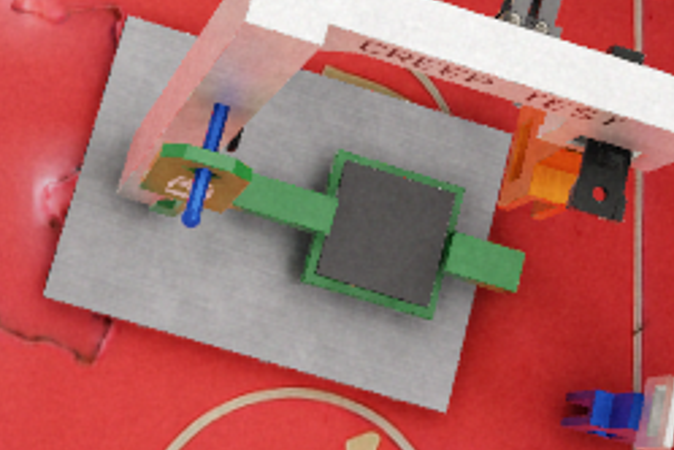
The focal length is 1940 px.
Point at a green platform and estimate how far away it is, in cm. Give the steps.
Location: (407, 220)
Edge pixels: (357, 297), (397, 168)
Apparent size = sqrt((397 - 357)^2 + (297 - 168)^2) = 135 px
Real size ≈ 6.0 cm
Distance = focal length * real size / apparent size = 1940 * 6.0 / 135 = 86.2 cm
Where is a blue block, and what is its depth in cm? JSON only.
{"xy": [656, 421], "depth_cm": 80.5}
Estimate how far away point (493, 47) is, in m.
0.528
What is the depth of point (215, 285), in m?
0.849
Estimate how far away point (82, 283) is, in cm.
83.8
